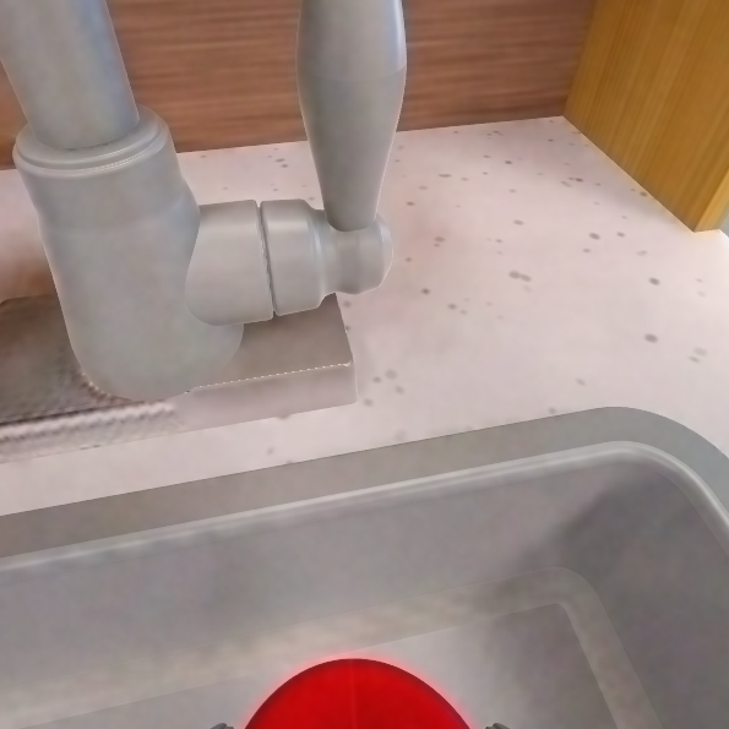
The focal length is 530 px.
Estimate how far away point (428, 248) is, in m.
0.197
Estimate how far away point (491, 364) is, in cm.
15.7
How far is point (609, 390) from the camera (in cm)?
15.0
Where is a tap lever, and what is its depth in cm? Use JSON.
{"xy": [353, 11], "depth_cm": 8.9}
